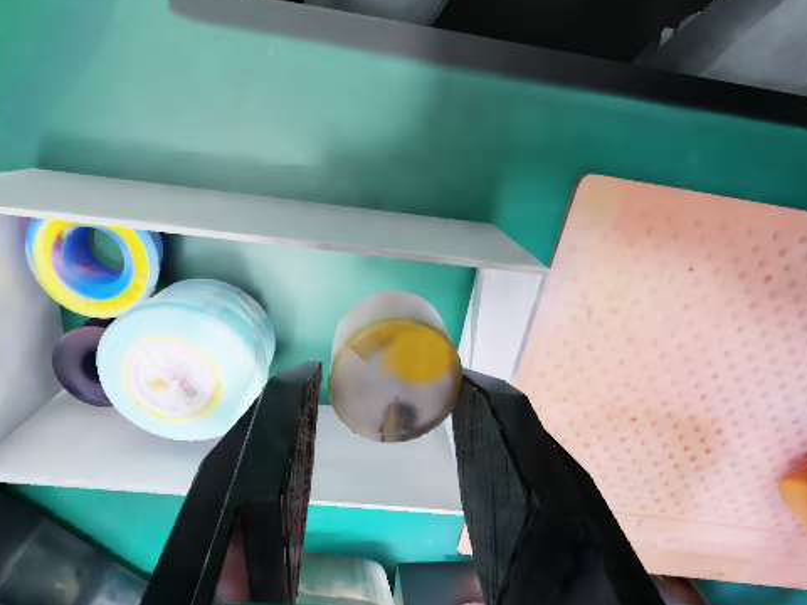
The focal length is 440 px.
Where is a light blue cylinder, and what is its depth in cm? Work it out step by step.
Pixel: (150, 352)
Edges: (127, 419), (250, 296)
Apparent span = √((250 − 127)² + (419 − 296)²) = 174 px
True span ≈ 5.8 cm
Depth = focal length × true span ÷ apparent span = 440 × 5.8 ÷ 174 = 14.7 cm
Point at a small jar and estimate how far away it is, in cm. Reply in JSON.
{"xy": [375, 373], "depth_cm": 9.3}
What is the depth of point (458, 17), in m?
0.760
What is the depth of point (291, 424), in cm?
6.7
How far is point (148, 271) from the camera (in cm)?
14.9
